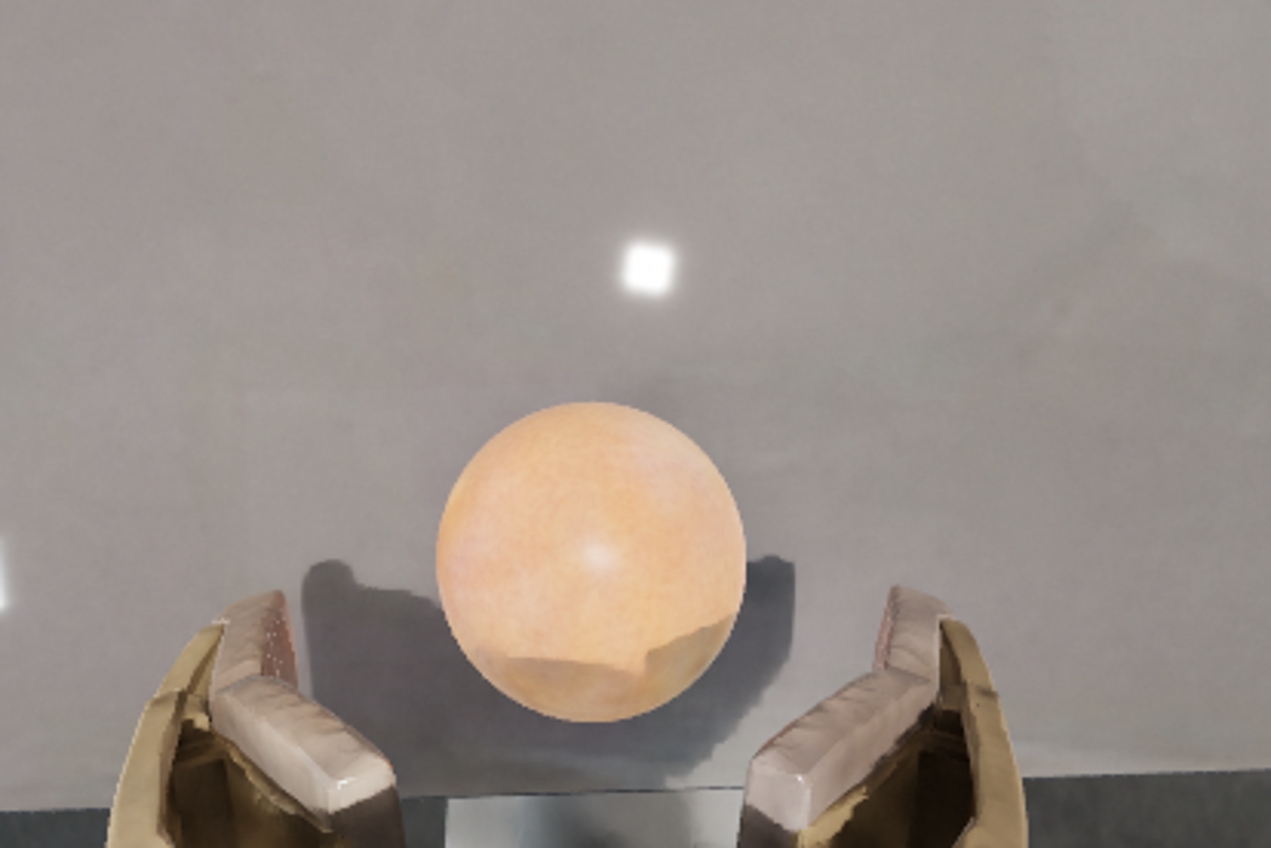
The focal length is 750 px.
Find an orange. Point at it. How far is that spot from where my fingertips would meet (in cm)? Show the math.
Where the fingertips would meet: pixel (584, 607), depth ≈ 18.4 cm
Orange: pixel (618, 502), depth ≈ 17.6 cm
Ahead = object depth - fingertip depth = 17.6 - 18.4 = -0.8 cm
Right of the fingertips ≈ 0.8 cm
Down from the fingertips ≈ -2.7 cm
Distance = √(ahead² + right² + down²) = √((-0.8)² + 0.8² + (-2.7)²) = 2.9 cm
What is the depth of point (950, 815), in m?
0.118
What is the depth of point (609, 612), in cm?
17.0
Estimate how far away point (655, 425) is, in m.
0.200
